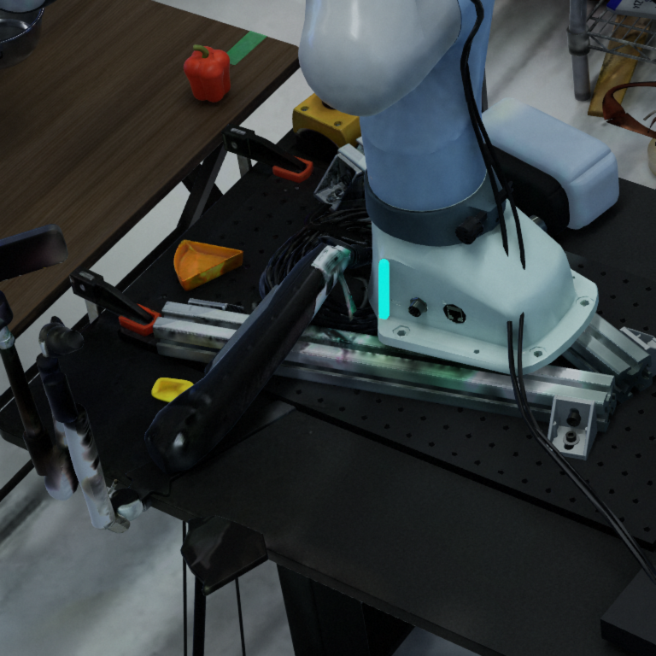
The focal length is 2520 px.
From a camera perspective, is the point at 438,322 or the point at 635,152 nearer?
the point at 438,322

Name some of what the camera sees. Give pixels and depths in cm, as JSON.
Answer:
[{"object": "orange wedge tray", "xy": [206, 267], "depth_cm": 257.2}, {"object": "long black bar", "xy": [190, 418], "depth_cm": 236.4}, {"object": "red bell pepper", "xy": [209, 75], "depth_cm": 277.0}]

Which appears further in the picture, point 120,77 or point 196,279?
point 120,77

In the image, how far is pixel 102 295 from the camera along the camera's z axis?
254.0 cm

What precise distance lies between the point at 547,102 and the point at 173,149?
1.236 metres

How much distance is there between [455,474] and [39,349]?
137.8 centimetres

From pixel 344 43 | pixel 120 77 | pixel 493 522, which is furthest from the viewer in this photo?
pixel 120 77

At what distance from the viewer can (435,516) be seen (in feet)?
7.557

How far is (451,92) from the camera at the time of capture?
7.368 feet

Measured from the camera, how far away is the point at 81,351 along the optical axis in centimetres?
252.7

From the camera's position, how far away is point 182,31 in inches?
115.03

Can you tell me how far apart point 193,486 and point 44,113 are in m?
0.641

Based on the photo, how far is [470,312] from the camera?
7.631 ft

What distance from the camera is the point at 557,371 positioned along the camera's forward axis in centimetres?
234.9

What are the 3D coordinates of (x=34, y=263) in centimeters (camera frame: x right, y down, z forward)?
(-25.4, -5.6, 217.6)

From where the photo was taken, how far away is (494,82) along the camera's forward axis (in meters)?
3.931

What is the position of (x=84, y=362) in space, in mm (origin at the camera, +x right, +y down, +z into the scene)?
(-243, 35, 2514)

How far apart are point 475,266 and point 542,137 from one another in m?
0.293
